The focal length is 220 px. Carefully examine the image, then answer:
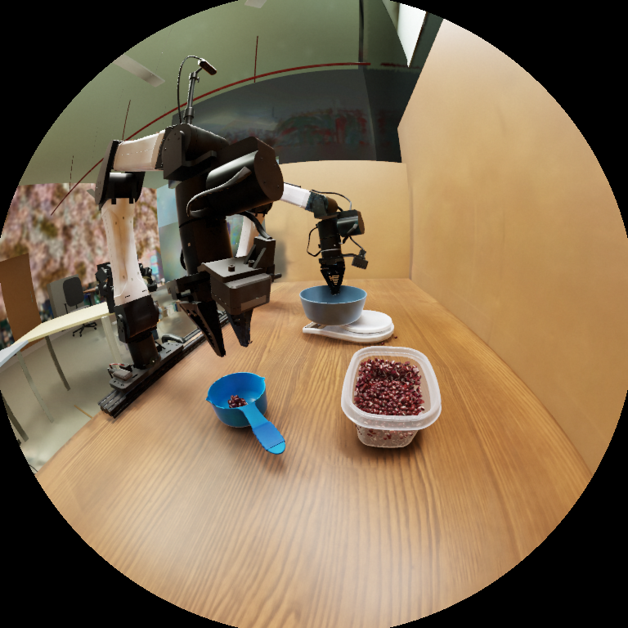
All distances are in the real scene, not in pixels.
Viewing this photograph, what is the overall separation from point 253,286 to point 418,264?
3.563 feet

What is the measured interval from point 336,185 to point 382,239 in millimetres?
405

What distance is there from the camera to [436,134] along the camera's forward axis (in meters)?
0.548

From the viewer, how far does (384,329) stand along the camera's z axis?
0.501 metres

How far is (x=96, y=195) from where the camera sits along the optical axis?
0.750 feet

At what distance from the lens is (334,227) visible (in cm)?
57.2

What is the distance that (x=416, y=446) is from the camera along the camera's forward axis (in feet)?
0.742

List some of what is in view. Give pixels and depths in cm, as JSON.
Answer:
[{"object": "clear plastic container", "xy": [401, 354], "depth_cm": 32.6}, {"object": "blue scoop", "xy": [240, 417], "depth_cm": 26.1}, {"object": "bowl", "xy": [347, 300], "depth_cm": 61.5}]

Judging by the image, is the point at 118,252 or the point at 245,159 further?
the point at 118,252

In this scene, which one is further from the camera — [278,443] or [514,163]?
[514,163]

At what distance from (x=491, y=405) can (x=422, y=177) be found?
3.203 ft

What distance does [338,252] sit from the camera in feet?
1.921

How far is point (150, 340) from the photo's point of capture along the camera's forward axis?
36.5 centimetres

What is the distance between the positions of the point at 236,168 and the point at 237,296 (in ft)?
0.376

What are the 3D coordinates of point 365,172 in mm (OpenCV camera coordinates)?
(291, -794, 1048)

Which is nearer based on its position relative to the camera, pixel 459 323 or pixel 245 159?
pixel 245 159

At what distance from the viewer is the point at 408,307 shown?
29.39 inches

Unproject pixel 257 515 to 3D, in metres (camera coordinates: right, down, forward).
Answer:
(-0.057, 0.204, 0.155)
